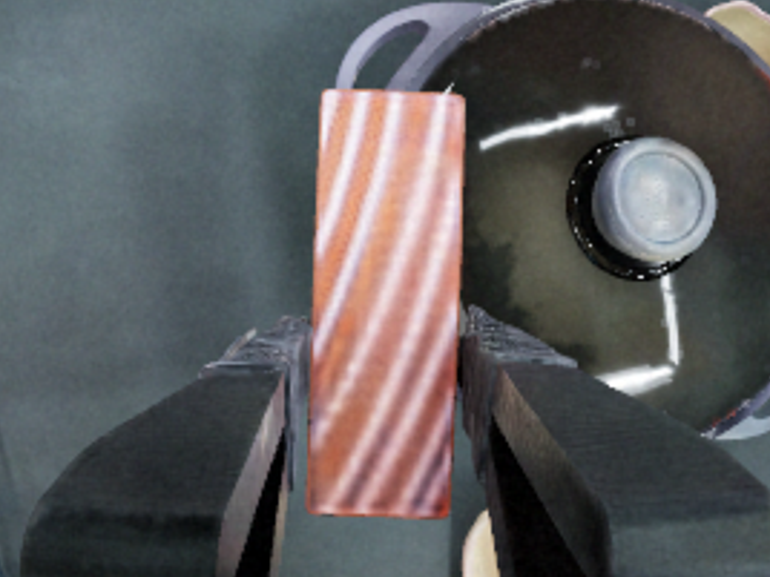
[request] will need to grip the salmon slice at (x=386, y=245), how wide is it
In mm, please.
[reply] 25 mm, roughly.
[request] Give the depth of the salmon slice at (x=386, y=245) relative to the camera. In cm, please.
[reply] I'd say 14 cm.
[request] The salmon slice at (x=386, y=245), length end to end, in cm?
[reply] It's about 7 cm long.
